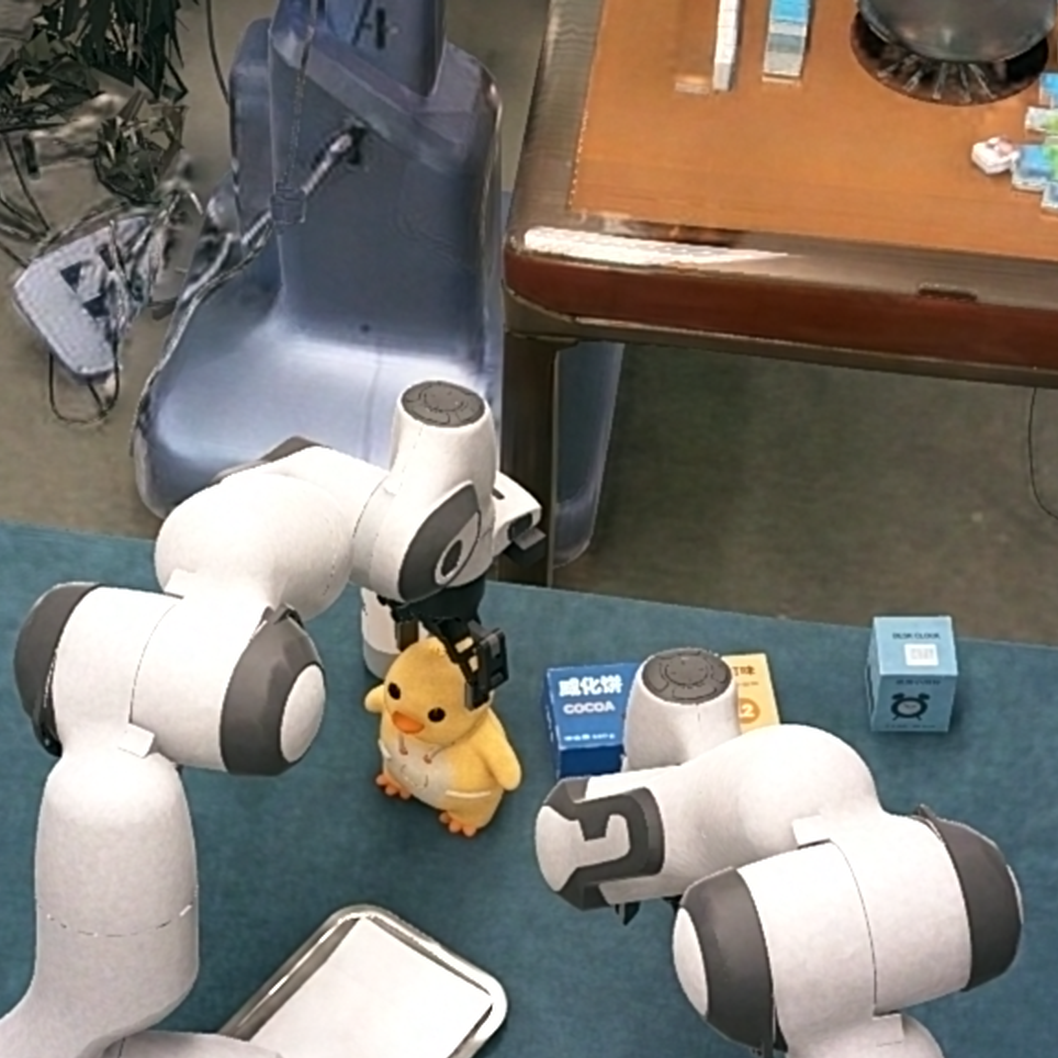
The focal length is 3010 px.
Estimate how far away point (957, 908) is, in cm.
184.2
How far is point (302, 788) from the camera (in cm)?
279.3
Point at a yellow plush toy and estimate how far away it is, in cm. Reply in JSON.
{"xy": [412, 693], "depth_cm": 263.5}
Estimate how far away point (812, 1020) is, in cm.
184.3
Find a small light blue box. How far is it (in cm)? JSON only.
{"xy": [915, 693], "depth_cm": 281.6}
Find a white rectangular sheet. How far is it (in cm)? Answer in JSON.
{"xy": [348, 1033], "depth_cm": 260.8}
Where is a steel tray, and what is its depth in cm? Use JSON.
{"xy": [348, 921], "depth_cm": 267.3}
